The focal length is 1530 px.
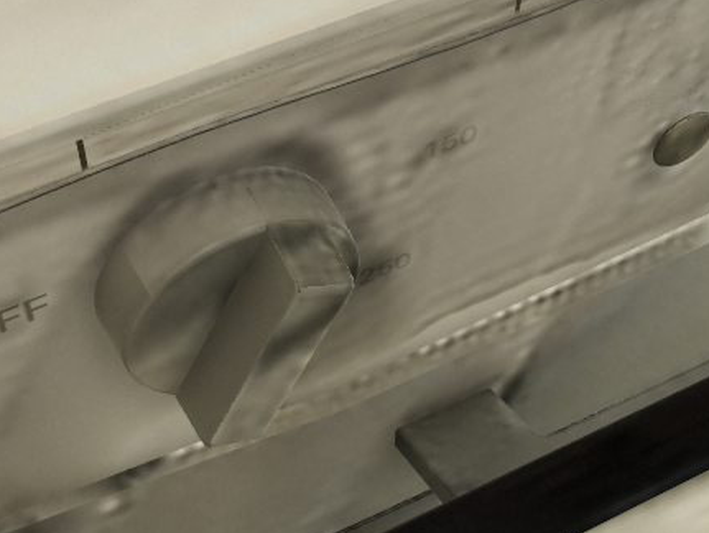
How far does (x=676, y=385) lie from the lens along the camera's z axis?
0.288m

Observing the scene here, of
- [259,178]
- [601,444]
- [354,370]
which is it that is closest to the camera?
[601,444]

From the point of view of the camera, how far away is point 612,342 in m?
0.298

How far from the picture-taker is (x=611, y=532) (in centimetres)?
11.8

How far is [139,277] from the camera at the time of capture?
0.667ft

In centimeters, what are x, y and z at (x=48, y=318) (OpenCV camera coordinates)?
(-4.3, 0.7, 21.3)

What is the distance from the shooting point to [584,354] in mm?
296

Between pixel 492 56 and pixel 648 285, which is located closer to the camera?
pixel 492 56

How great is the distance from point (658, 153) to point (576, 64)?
0.038m

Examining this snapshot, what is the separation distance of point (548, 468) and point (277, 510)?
168mm

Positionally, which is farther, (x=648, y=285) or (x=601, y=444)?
(x=648, y=285)

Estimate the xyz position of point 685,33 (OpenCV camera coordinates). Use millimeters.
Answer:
(51, -36, 237)

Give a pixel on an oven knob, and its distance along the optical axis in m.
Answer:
(221, 288), 0.208 m

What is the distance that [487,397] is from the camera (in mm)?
286

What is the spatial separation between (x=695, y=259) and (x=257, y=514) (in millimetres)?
95

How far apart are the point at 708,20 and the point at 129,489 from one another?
120 millimetres

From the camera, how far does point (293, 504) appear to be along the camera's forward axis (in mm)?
286

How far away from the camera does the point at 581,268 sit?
281 millimetres
